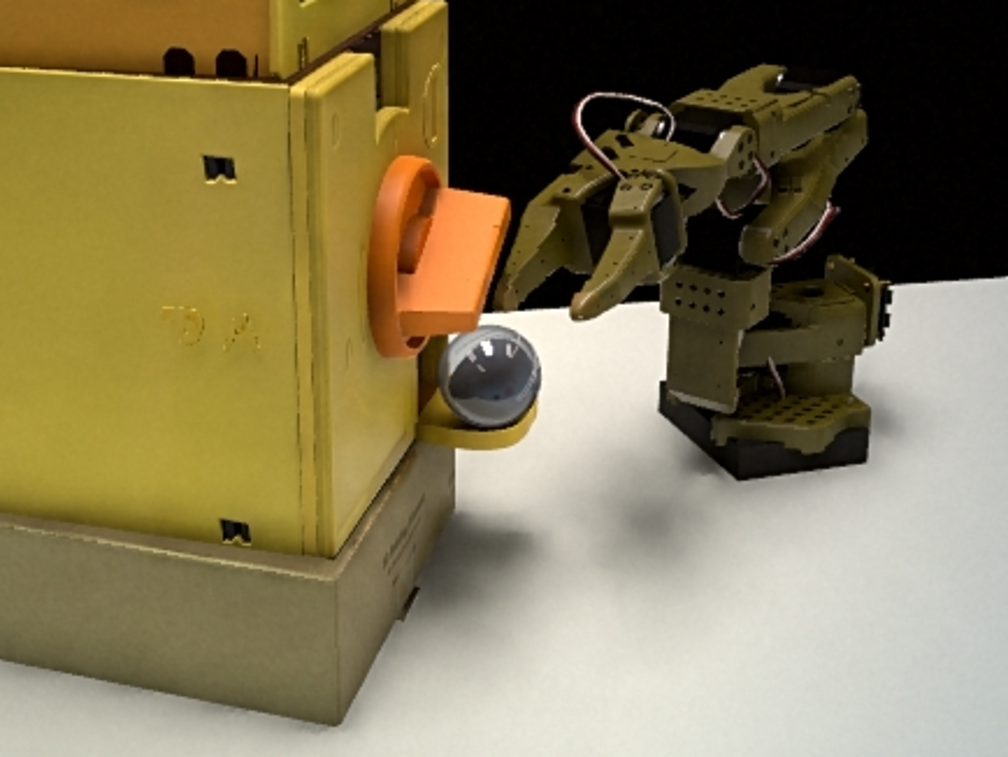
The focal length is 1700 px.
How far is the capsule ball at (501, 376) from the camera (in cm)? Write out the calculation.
Physical span ≈ 5.0 cm
Opposite edges: (436, 376), (541, 376)
Span in pixels = 541 - 436 = 105 px
Depth = focal length · physical span / span in pixels = 1700 · 5.0 / 105 = 81.0 cm
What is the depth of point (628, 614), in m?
0.802
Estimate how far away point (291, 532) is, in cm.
71.4
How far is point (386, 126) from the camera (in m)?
0.730
